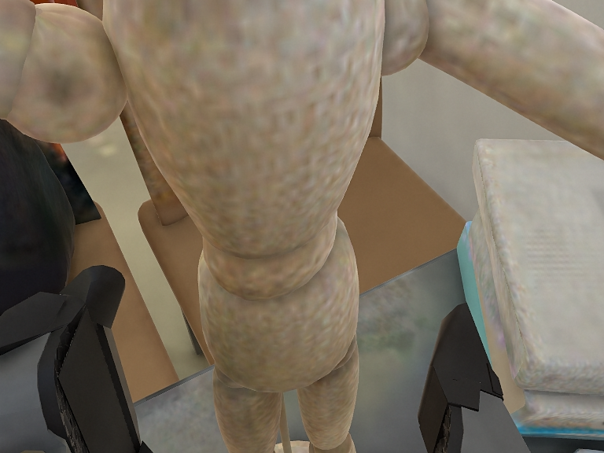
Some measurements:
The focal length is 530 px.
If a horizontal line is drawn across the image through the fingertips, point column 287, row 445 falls below it.
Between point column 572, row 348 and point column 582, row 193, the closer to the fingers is point column 572, row 348.
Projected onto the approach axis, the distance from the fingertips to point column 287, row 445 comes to 1.6 centimeters.
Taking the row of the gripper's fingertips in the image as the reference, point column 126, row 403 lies below it.
